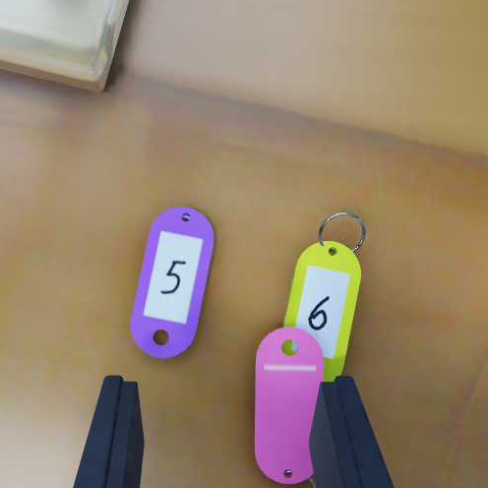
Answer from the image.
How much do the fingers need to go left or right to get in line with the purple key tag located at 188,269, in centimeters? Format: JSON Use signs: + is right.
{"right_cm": -1.1}
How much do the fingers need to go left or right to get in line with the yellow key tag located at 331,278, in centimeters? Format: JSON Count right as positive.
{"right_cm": 3.5}
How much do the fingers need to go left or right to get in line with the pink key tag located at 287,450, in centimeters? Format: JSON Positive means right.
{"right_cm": 2.1}
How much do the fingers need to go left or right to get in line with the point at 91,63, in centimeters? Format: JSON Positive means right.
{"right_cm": -3.9}
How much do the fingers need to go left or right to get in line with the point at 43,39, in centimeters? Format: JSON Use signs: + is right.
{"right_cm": -5.4}
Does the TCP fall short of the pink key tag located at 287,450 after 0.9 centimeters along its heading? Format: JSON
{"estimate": true}
